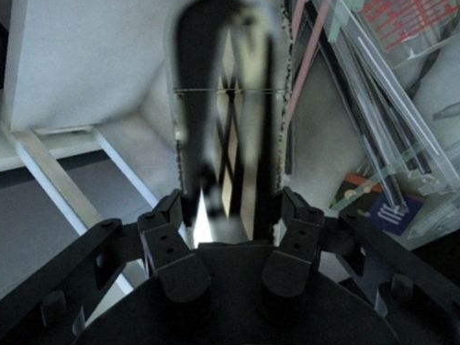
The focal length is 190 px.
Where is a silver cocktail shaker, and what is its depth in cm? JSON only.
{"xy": [207, 62], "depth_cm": 8.0}
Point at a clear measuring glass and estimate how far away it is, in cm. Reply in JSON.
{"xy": [412, 27], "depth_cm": 10.7}
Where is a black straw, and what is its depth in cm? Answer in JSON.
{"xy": [387, 119], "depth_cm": 14.2}
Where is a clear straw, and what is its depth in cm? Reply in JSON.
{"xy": [418, 124], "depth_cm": 12.8}
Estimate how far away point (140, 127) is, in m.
0.244
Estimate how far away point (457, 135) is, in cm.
13.9
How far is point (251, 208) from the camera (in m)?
0.102
